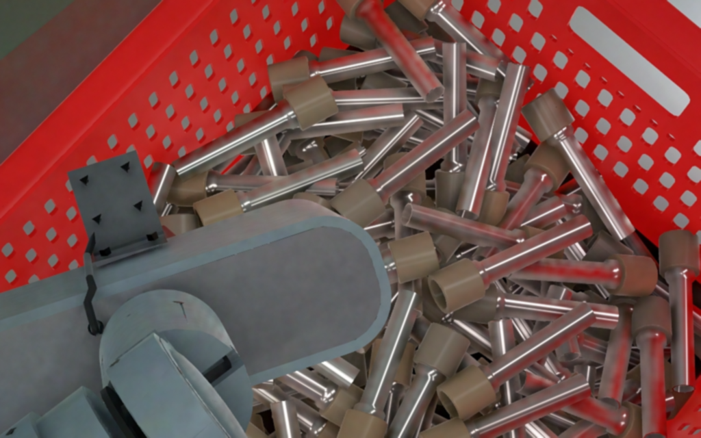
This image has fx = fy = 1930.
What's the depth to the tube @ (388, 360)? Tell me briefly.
About 0.940 m from the camera.
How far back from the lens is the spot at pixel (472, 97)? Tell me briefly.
About 1.007 m from the camera.
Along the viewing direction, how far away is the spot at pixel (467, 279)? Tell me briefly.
Looks like 0.943 m.
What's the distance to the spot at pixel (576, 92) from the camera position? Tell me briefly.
Its depth is about 0.999 m.
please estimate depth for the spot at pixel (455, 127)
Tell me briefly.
The camera is 0.970 m from the spot at pixel (455, 127).
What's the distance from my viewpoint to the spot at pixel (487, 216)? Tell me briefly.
Depth: 0.986 m.
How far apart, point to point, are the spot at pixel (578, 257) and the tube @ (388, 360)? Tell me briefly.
Roughly 0.138 m in a straight line.
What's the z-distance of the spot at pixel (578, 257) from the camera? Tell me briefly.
1.018 m, roughly.
